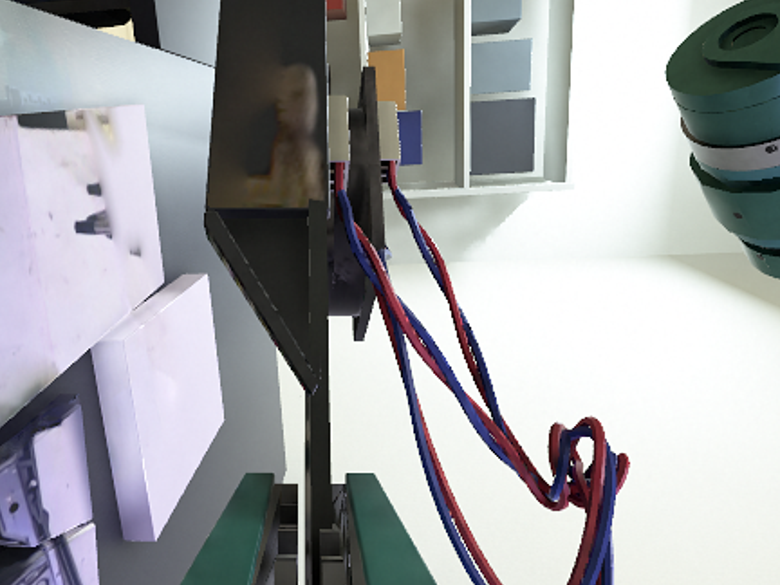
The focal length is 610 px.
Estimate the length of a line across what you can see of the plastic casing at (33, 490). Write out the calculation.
Actual span ≈ 6.5 cm
Opposite edges: (16, 434), (49, 539)
Span in pixels = √((49 − 16)² + (539 − 434)²) = 110 px
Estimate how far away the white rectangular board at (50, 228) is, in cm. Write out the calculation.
Actual span ≈ 17.4 cm
Opposite edges: (34, 114), (70, 366)
Span in pixels = √((70 − 34)² + (366 − 114)²) = 255 px
Distance = focal length × actual span / span in pixels = 610 × 17.4 / 255 = 41.6 cm
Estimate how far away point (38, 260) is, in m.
0.400
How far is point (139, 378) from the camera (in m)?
0.503
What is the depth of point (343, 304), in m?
0.111
